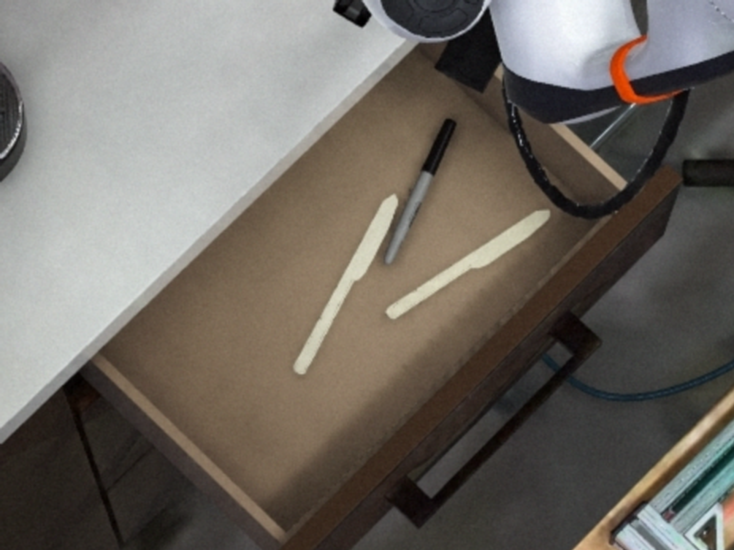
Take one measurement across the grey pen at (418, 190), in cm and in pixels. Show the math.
Actual span ~ 13.6 cm
Edge pixels: (385, 264), (451, 120)
Span in pixels = sqrt((451 - 385)**2 + (264 - 120)**2) = 158 px
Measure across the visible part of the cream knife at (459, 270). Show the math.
Actual span ~ 16.3 cm
Edge pixels: (388, 317), (549, 212)
Span in pixels = sqrt((549 - 388)**2 + (317 - 212)**2) = 192 px
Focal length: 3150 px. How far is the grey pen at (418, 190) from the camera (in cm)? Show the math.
Depth = focal length * actual span / span in pixels = 3150 * 13.6 / 158 = 271.1 cm
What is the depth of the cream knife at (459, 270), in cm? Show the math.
Depth = focal length * actual span / span in pixels = 3150 * 16.3 / 192 = 267.4 cm
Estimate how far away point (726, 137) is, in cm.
339.4
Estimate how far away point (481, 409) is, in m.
2.576
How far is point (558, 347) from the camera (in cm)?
332.2
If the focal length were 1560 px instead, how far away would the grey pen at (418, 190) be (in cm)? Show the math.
Depth = focal length * actual span / span in pixels = 1560 * 13.6 / 158 = 134.3 cm
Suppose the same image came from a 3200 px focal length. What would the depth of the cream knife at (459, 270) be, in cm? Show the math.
Depth = focal length * actual span / span in pixels = 3200 * 16.3 / 192 = 271.7 cm
